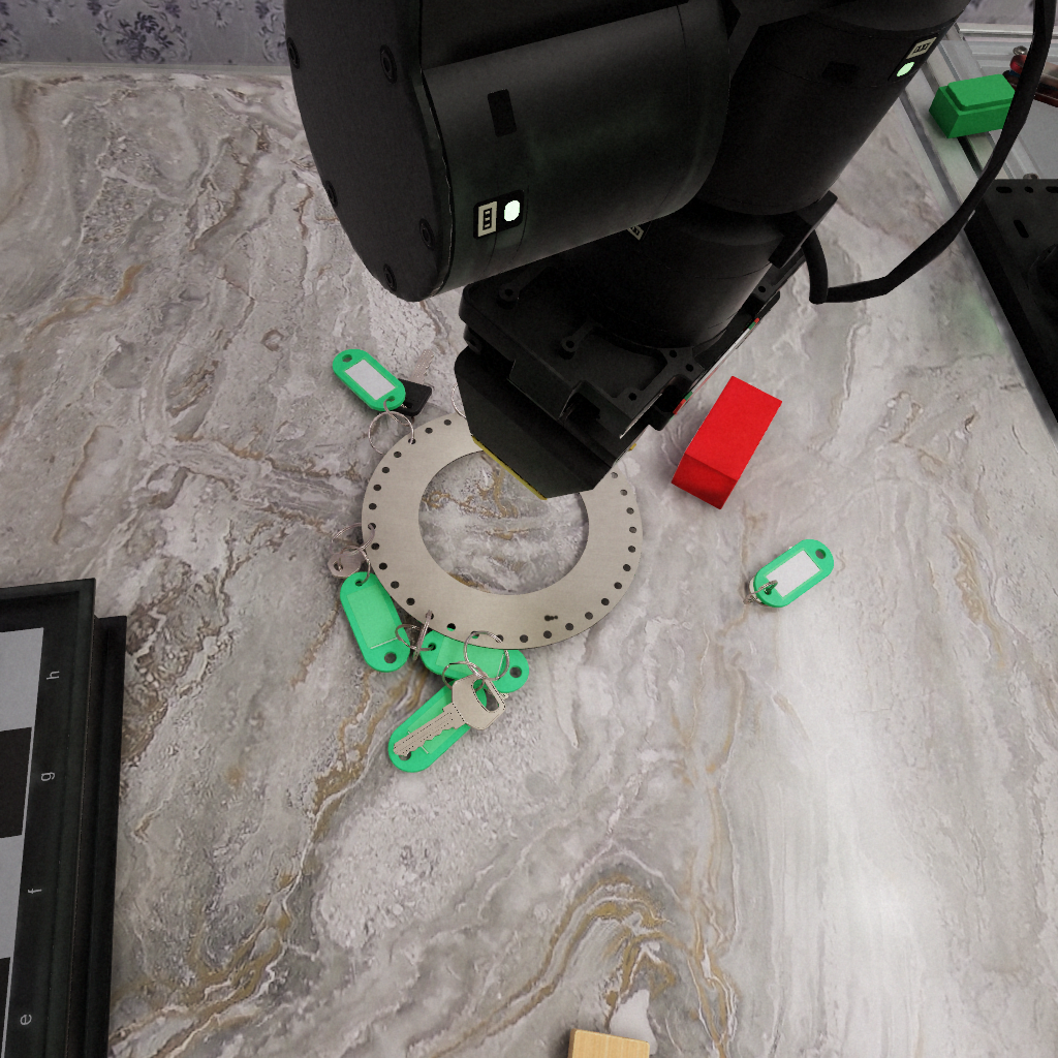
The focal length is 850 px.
The red block at pixel [741, 409] has a width of 1.2 inches.
At its longest, the red block at pixel [741, 409] measures roughly 2.6 inches.
To fit around the green key tag at pixel [790, 578], the fingers should spread 0.9 inches.
Of the red block at pixel [741, 409] and the green block at pixel [971, 102], the one farther from the camera is the green block.
